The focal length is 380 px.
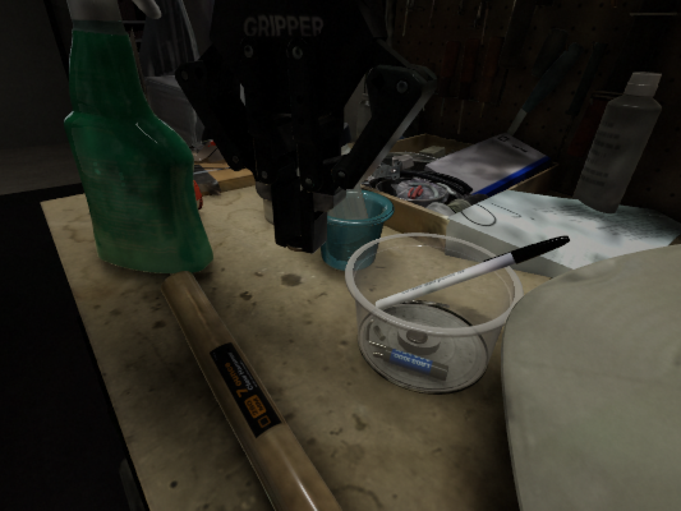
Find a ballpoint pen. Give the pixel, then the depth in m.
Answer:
(506, 258), 0.265 m

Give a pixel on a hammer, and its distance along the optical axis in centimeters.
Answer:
(233, 376), 23.1 centimeters

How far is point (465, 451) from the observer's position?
21.7 cm

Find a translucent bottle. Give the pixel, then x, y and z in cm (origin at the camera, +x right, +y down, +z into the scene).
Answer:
(639, 122), at (31.8, -14.2, 41.2)

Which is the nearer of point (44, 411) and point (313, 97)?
point (313, 97)

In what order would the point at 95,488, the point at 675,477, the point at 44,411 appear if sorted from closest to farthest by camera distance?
1. the point at 675,477
2. the point at 95,488
3. the point at 44,411

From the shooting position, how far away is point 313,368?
0.870 feet

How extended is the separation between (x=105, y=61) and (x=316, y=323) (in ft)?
0.835

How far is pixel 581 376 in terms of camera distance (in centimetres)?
17.7

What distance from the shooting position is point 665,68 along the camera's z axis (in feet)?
1.496

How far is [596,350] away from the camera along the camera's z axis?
18.9 cm

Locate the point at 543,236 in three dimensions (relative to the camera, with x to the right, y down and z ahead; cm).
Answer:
(21.0, -1.9, 39.8)

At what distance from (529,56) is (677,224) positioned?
300mm

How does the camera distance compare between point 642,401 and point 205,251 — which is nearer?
point 642,401

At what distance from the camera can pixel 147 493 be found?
18.9cm

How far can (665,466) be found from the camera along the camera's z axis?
0.152 metres

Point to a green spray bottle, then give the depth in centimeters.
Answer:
(146,157), 30.2 centimeters

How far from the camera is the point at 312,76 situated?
159 mm

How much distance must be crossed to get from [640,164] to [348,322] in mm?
463

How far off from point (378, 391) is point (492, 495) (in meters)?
0.082

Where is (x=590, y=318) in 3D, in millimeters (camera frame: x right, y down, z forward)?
(134, 34, 207)
